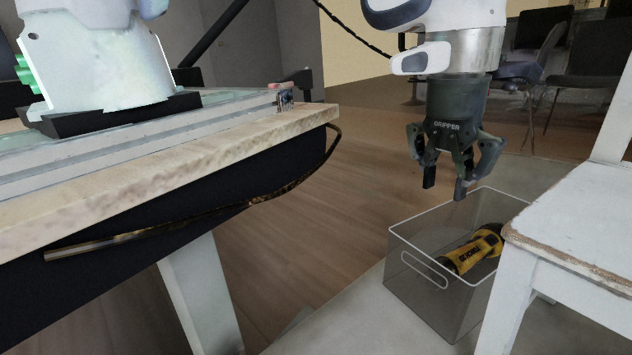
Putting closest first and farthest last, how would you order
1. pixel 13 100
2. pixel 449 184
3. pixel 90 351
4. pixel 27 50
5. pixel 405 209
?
pixel 27 50
pixel 13 100
pixel 90 351
pixel 405 209
pixel 449 184

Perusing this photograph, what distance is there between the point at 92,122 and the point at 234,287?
97.9 centimetres

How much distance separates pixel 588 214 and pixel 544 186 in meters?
0.344

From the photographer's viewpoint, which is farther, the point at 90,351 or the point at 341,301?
the point at 90,351

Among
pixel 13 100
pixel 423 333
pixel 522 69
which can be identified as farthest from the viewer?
pixel 13 100

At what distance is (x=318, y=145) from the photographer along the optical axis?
55.8 centimetres

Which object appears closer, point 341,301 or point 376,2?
point 376,2

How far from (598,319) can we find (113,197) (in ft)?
1.497

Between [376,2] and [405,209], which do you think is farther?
[405,209]

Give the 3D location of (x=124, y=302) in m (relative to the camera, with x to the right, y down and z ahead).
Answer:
(-0.758, 0.497, 1.122)

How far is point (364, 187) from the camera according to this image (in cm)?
184.7

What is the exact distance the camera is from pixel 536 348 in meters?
0.458

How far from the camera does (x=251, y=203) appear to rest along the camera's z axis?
0.385 metres

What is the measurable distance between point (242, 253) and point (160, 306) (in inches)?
14.85

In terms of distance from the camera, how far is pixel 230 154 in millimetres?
366

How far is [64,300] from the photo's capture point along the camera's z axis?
0.274m

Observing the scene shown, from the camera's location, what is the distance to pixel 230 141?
0.372 m

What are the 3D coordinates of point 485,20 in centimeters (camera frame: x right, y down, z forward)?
(18.4, -17.0, 30.7)

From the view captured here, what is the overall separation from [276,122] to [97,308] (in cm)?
119.3

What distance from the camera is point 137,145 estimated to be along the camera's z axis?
1.108ft

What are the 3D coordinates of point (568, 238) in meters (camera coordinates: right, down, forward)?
(0.240, 0.058, 0.269)

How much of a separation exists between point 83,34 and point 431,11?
0.389m

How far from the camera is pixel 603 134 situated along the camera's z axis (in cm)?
40.3
